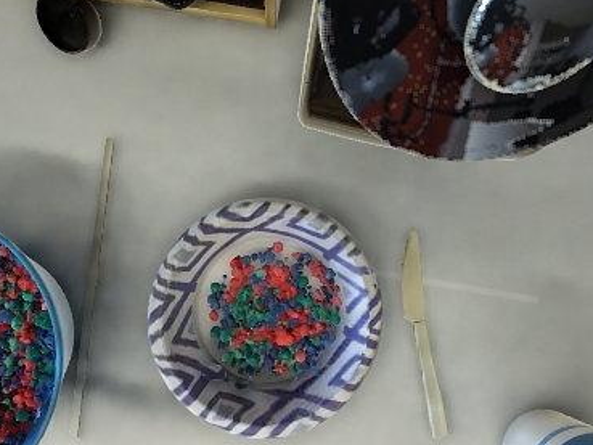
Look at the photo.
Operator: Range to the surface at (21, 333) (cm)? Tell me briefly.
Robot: Looks like 22.6 cm.
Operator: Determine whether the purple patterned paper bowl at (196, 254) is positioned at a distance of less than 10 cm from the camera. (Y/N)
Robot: N.
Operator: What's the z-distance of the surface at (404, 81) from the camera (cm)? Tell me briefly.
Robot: Looks like 15.1 cm.
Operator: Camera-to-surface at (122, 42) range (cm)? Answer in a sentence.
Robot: It's about 28.0 cm away.
